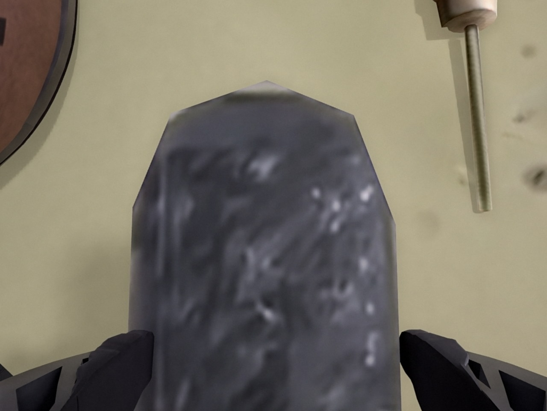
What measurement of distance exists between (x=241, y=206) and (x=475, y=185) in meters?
0.086

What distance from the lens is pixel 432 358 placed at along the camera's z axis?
0.101 m

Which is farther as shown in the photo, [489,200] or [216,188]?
[489,200]

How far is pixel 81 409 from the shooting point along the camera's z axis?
8.1cm

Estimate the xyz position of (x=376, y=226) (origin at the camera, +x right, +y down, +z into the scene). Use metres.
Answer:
(0.026, 0.005, 0.120)

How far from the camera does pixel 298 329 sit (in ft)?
0.381

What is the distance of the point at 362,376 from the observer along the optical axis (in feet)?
0.375

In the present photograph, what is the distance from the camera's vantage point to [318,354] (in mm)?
115

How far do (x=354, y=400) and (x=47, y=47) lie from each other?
0.132 meters

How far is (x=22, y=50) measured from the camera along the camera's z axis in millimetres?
133

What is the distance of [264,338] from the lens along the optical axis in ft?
0.380

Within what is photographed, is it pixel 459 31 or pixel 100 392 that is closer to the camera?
pixel 100 392

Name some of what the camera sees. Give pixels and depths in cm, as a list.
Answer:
- wooden handled awl (453,17): 15.4 cm

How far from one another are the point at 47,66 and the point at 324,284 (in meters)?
0.106

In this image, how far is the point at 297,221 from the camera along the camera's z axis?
120mm

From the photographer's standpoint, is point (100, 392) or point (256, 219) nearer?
point (100, 392)

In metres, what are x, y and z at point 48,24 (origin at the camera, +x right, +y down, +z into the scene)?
(-0.068, -0.054, 0.144)
